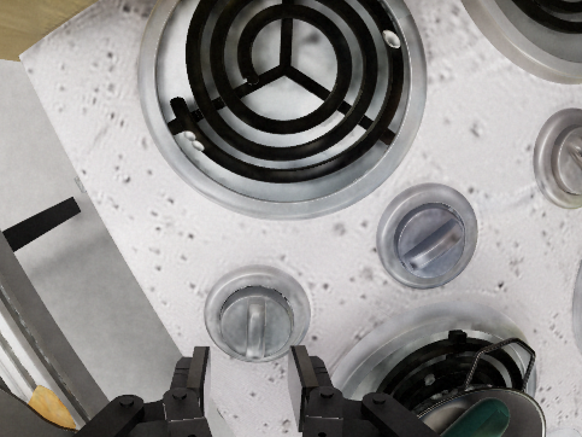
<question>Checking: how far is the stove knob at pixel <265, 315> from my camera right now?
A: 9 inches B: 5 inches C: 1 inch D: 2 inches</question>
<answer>A</answer>
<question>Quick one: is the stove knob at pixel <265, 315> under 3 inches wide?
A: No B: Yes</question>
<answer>B</answer>
